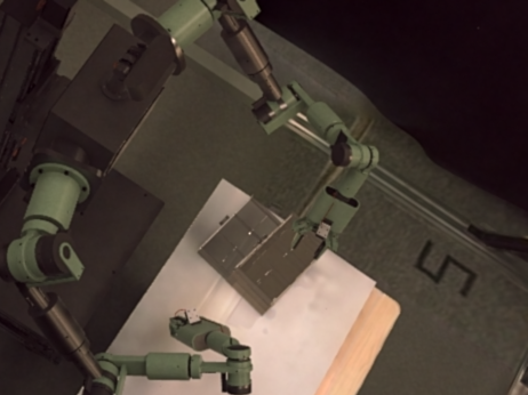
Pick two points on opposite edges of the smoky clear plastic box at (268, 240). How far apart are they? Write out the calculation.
Real size ≈ 24.9 cm
Edge pixels: (227, 282), (295, 214)
Apparent size = √((295 − 227)² + (282 − 214)²) = 96 px
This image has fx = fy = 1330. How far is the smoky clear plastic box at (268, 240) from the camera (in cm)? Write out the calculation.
Depth = focal length × real size ÷ apparent size = 1330 × 24.9 ÷ 96 = 345.0 cm
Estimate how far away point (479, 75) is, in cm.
403.5
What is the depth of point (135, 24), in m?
3.046
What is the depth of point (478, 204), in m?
4.525
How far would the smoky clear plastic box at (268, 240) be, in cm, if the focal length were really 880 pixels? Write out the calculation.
Depth = focal length × real size ÷ apparent size = 880 × 24.9 ÷ 96 = 228.2 cm
